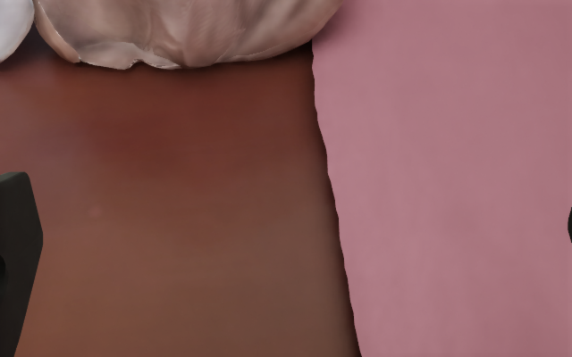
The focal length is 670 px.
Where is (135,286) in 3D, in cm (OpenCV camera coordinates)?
(-4.3, 3.1, 19.2)

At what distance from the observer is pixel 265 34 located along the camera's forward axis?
9.99 inches

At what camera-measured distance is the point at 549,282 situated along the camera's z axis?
0.182 m

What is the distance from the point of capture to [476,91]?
23.8 centimetres

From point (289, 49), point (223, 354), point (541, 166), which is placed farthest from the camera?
point (289, 49)

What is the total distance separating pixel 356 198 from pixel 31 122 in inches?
4.76

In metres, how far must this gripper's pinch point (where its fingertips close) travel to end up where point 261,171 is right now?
0.115

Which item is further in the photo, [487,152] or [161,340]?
[487,152]

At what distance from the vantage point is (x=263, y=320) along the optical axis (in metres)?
0.185

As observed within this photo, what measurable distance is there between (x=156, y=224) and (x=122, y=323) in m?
0.035

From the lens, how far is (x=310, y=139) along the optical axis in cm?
23.4

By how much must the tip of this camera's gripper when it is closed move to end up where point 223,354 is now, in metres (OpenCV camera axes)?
(-0.020, 0.044, 0.068)

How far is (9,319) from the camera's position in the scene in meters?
0.099

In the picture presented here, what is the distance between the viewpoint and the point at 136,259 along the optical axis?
19.9 centimetres

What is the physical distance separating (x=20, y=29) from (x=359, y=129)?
13.0 centimetres

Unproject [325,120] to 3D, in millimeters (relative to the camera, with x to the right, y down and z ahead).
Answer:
(14, -20, 231)

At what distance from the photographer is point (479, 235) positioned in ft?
0.635

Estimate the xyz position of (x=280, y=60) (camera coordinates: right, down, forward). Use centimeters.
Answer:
(-0.2, -4.7, 26.5)

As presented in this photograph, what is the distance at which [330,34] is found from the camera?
0.264 meters

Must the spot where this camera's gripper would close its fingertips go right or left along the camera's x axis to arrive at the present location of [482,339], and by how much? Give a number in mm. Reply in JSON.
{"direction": "right", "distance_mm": 47}

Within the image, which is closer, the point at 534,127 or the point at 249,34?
the point at 534,127

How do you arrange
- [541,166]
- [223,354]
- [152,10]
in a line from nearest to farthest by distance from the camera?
[223,354]
[541,166]
[152,10]

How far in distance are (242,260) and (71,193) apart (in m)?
0.063

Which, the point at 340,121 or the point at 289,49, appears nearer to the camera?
the point at 340,121

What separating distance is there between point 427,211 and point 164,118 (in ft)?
0.332

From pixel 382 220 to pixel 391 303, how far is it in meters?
0.028

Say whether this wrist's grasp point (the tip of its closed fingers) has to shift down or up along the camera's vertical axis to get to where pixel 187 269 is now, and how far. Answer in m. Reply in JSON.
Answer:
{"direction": "down", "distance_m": 0.024}
